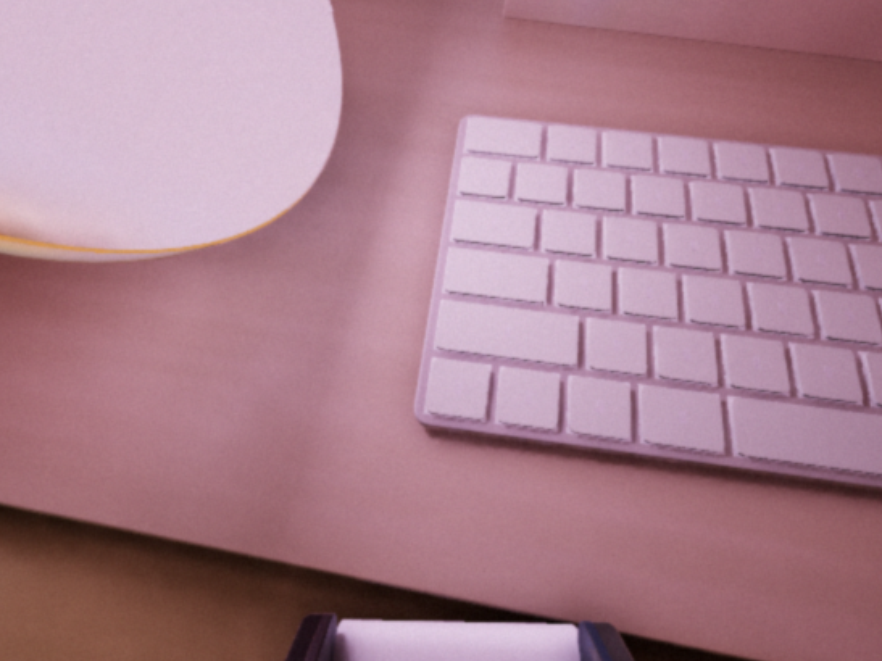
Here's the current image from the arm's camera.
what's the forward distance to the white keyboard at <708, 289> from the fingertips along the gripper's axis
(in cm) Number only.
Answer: 4.4
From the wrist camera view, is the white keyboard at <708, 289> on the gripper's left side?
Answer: no
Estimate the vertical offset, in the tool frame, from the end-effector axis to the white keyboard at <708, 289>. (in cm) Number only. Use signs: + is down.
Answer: -7.9
